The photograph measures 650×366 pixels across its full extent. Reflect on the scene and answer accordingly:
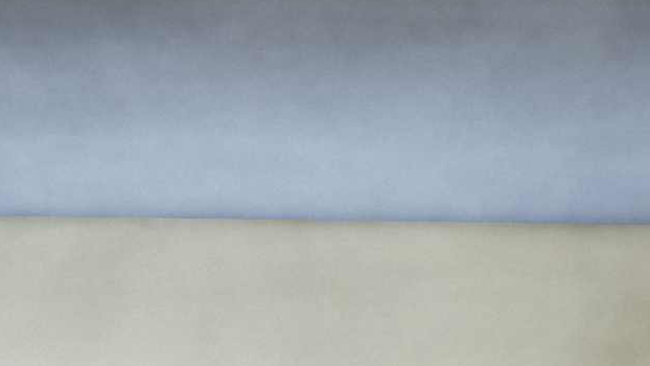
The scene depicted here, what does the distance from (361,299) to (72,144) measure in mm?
166

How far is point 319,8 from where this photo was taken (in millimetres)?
280

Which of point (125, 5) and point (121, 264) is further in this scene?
point (121, 264)

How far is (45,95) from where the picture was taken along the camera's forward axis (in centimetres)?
31.0

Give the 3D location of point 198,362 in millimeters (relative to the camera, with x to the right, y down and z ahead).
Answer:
(-54, 76, 268)

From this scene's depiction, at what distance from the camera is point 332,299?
0.297 m

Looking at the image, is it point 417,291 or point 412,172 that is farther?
point 412,172

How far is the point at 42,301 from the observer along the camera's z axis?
29.9cm

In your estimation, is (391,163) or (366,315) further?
(391,163)

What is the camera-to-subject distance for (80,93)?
30.9cm

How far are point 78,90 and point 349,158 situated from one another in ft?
0.446

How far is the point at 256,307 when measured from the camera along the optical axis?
0.963 feet

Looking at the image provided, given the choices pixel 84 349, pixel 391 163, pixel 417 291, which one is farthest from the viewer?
pixel 391 163

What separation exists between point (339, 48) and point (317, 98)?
1.10 inches

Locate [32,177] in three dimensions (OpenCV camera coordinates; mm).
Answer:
(-154, -3, 338)

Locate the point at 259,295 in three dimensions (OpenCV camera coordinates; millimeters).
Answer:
(-31, 54, 300)

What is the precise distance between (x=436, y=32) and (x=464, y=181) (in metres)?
0.084

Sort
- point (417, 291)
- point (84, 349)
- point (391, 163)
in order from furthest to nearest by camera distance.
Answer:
1. point (391, 163)
2. point (417, 291)
3. point (84, 349)

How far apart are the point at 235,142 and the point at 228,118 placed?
0.014 metres

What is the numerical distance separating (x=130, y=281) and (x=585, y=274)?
225mm

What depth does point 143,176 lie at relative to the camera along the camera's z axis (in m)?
0.335

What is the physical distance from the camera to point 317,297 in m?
0.298

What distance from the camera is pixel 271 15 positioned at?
0.282m
